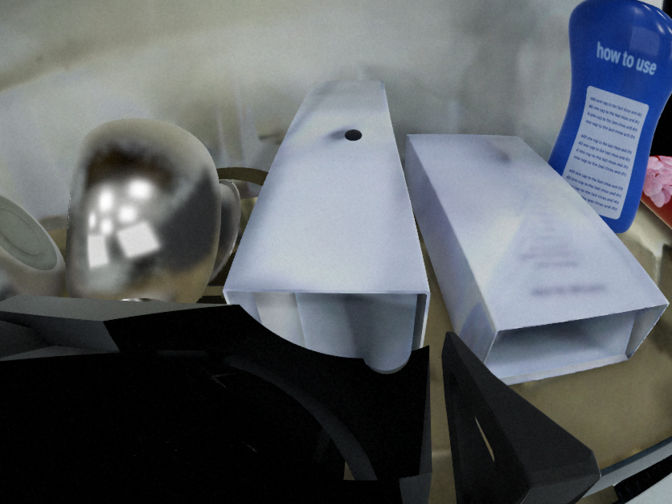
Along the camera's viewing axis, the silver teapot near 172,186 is 0.17 metres out.
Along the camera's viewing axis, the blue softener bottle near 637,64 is 0.19 metres out.
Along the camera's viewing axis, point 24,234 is 0.19 metres out.
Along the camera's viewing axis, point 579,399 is 0.17 metres out.
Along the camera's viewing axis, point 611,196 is 0.26 metres out.
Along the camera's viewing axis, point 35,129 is 0.32 metres out.
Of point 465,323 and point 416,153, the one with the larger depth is point 416,153.
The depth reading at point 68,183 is 0.37 metres.
